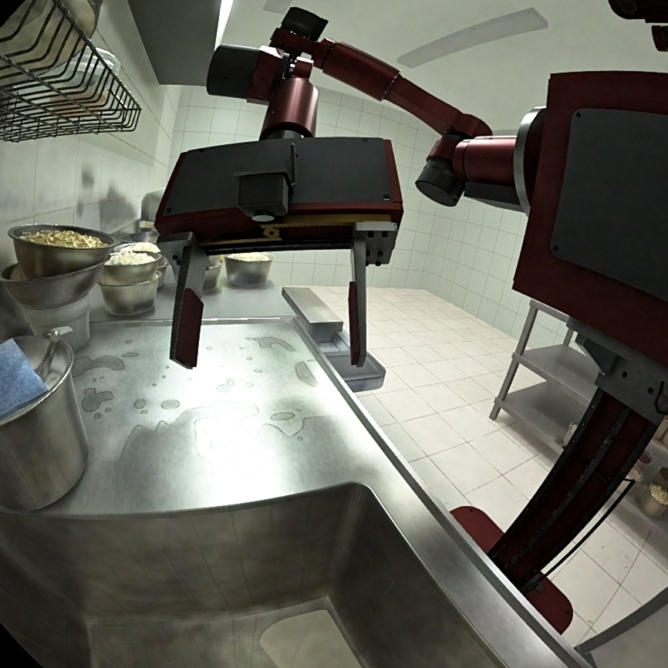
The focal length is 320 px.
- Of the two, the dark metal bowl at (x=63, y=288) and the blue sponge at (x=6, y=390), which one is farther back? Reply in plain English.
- The dark metal bowl lies farther out.
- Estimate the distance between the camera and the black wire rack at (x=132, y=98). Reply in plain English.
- 35.7 cm, roughly.
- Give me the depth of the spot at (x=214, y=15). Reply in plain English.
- About 77.5 cm.
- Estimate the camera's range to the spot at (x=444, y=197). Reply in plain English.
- 49.8 cm.
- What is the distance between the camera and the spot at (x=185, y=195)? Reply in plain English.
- That's 18.3 cm.
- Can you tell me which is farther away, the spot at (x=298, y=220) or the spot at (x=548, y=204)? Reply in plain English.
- Looks like the spot at (x=548, y=204).
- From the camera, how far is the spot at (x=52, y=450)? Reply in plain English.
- 22.4 cm, roughly.
